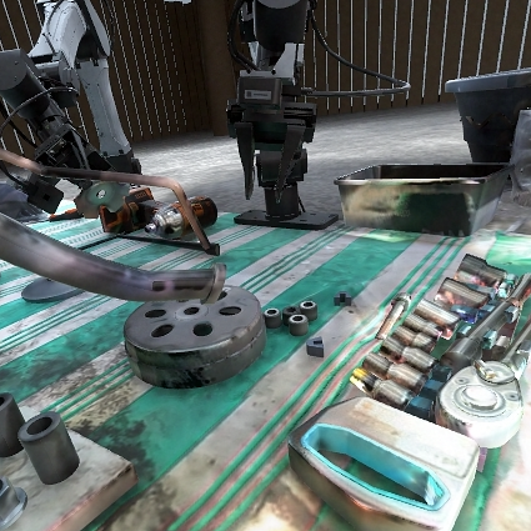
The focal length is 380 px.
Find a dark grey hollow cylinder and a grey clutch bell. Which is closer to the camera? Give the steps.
Dark grey hollow cylinder: pixel (50, 435), depth ≈ 22.4 cm
Grey clutch bell: pixel (164, 360), depth ≈ 31.6 cm
Compare the depths: 22.4 < 31.6
Answer: dark grey hollow cylinder
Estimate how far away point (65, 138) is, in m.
0.533
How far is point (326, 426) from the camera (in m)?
0.239
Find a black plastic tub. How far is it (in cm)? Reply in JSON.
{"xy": [466, 193], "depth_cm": 50.1}
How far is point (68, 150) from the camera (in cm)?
54.4
